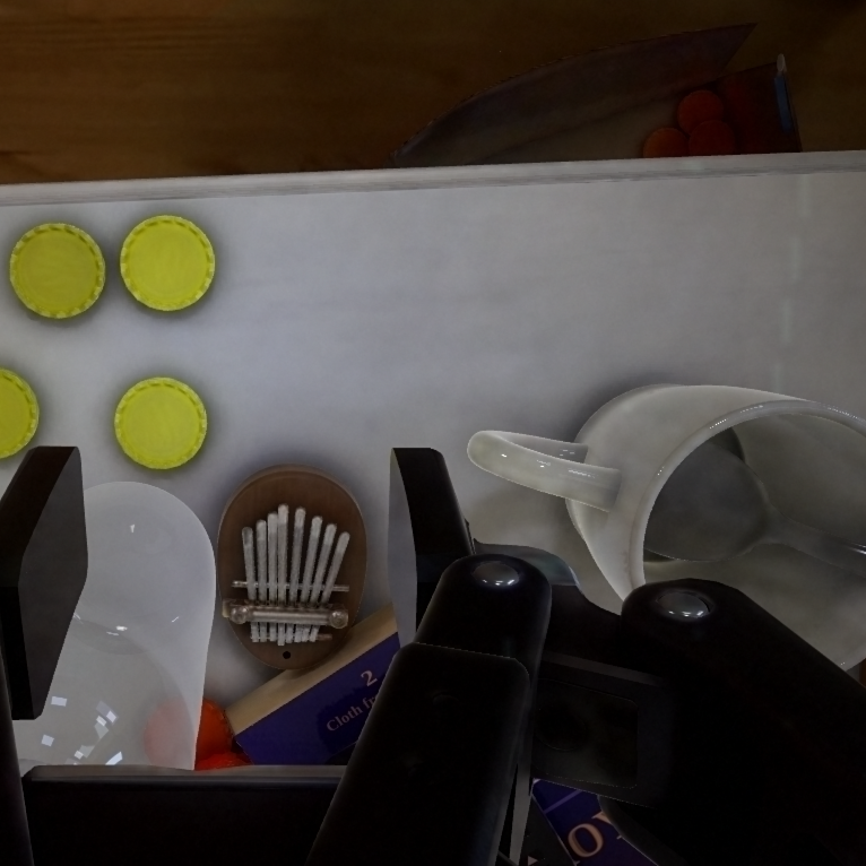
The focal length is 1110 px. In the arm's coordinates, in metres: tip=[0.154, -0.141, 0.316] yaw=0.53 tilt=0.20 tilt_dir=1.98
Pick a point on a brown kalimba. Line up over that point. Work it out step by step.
Brown kalimba: at (284, 608)
Going straight down, the gripper lands at: (251, 351)
Gap right in the picture: about 0.010 m
Gap up in the picture: about -0.085 m
Picture right, in the arm's axes = (cos(yaw), sin(yaw)) = (cos(0.53), sin(0.53)) = (0.863, 0.506)
Picture up, in the arm's axes = (-sin(yaw), cos(yaw)) = (-0.506, 0.863)
Move = gap right * picture right + gap up * picture up = 0.010 * (0.863, 0.506) + (-0.085) * (-0.506, 0.863) = (0.052, -0.068) m
Target = tip + move = (0.154, -0.141) + (0.052, -0.068) = (0.206, -0.209) m
Distance to move = sqrt(0.052^2 + (-0.068)^2) = 0.086 m
Already lined up (within 0.02 m)? 0.086 >= 0.02, so no
